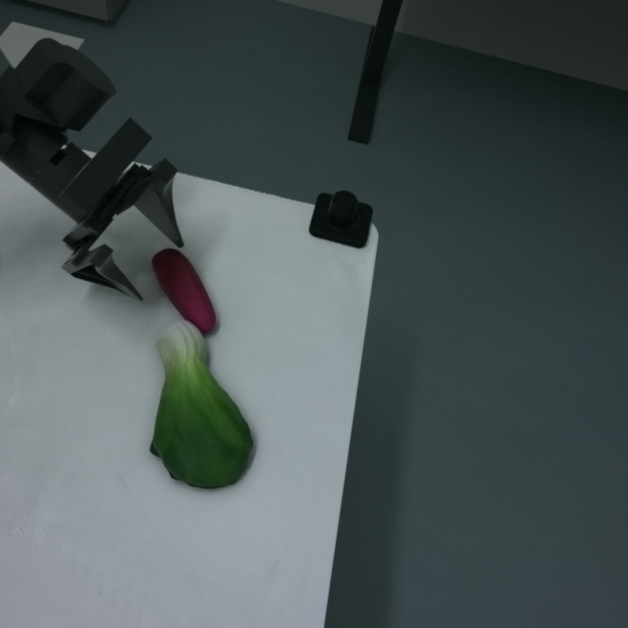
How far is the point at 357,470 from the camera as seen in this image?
1.462m

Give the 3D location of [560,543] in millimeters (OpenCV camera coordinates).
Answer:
(552, 514, 1445)

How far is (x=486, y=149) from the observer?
7.232 feet

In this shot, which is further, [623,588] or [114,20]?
[114,20]

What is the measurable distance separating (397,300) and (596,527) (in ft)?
2.395

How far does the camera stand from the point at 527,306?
72.08 inches

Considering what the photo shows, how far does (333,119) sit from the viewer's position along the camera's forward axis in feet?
7.072

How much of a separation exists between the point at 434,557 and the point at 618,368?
78.3 centimetres

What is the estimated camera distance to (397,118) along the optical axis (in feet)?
7.281

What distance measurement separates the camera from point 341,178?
2001 millimetres

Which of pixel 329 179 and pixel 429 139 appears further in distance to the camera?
pixel 429 139

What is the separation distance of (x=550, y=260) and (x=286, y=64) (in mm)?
1140

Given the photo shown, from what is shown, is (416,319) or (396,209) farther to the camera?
(396,209)

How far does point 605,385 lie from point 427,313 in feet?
1.662

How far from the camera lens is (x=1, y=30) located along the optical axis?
6.979 feet

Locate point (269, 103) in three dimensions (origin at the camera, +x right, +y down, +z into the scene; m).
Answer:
(-0.148, -0.700, 2.147)

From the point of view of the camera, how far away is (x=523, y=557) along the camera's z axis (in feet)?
4.636

